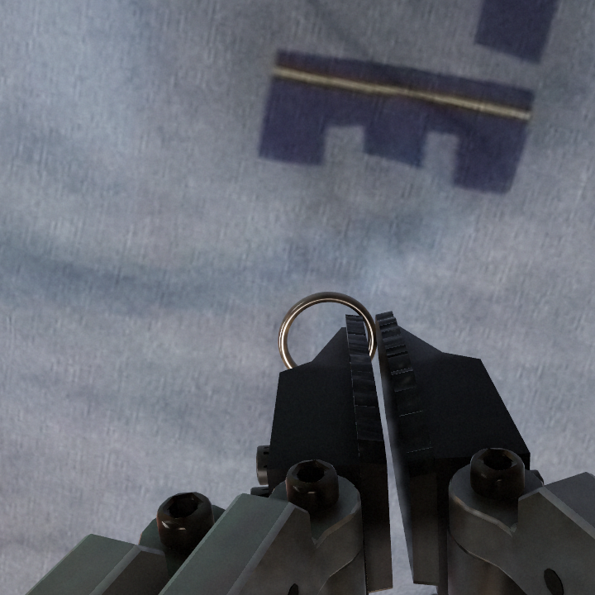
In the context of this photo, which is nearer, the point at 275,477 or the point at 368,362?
the point at 275,477

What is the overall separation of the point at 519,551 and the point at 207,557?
30 mm

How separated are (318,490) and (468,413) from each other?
28mm

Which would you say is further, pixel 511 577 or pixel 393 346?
pixel 393 346

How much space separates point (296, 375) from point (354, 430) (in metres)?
0.02

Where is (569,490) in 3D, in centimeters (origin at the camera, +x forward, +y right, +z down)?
(5.9, 2.3, 1.7)

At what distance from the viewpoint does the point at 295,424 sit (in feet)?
0.29

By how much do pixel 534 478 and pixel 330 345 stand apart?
0.172 feet

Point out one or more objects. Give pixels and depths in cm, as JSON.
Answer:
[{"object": "small silver ring", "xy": [287, 319], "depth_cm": 13.4}]

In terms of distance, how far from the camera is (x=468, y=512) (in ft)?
0.23

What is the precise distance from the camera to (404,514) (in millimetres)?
92

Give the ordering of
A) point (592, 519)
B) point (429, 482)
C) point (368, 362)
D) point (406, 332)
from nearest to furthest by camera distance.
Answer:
point (592, 519) → point (429, 482) → point (368, 362) → point (406, 332)

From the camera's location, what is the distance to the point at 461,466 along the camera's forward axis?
0.08 meters

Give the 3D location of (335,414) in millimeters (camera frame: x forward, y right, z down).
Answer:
(91, 5, 16)

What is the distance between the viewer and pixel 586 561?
0.06 meters

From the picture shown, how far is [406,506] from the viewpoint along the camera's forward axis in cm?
8.8

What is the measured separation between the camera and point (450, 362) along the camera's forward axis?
0.10 metres

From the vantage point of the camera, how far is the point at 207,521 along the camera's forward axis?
0.07 m
